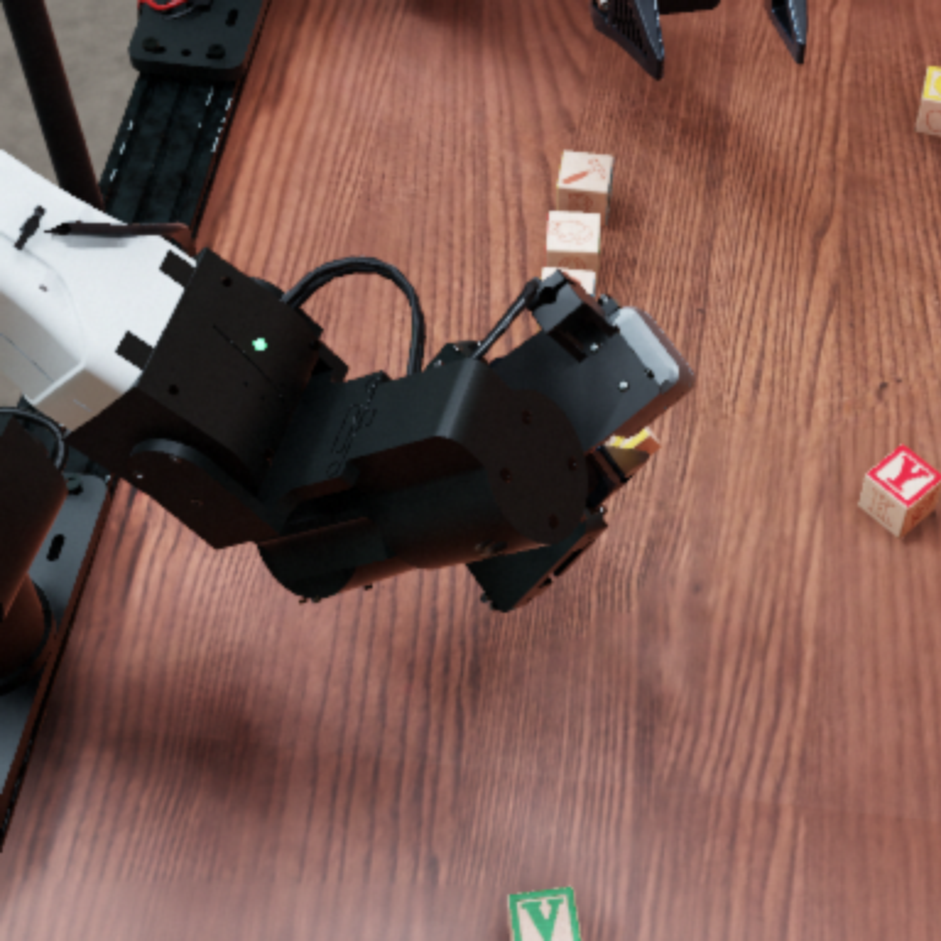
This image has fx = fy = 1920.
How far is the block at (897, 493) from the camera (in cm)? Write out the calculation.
Actual size ≈ 3.9 cm
Endpoints: (877, 519), (924, 461)
Apparent size = √((924 − 877)² + (519 − 461)²) = 75 px
Depth = focal length × actual size ÷ apparent size = 1920 × 3.9 ÷ 75 = 99.8 cm
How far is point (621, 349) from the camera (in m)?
0.761
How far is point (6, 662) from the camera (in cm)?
88.7
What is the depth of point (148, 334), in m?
0.658
